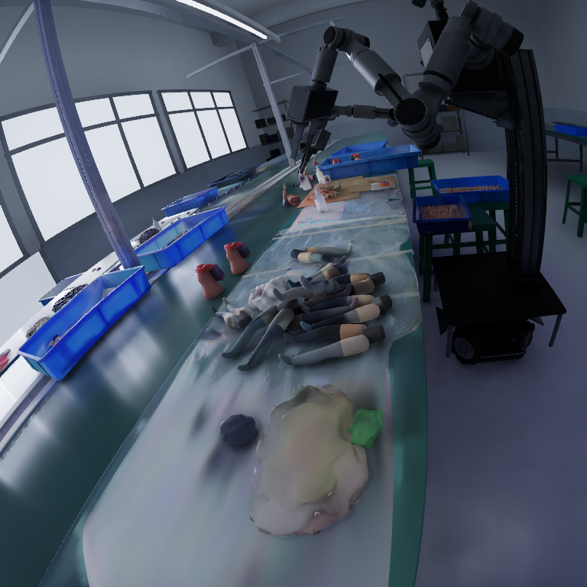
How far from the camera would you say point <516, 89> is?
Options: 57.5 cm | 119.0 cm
57.5 cm
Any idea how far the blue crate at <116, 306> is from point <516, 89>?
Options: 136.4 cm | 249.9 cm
136.4 cm
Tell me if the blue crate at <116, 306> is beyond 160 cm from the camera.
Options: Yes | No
No
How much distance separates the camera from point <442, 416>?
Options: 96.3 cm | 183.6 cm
96.3 cm
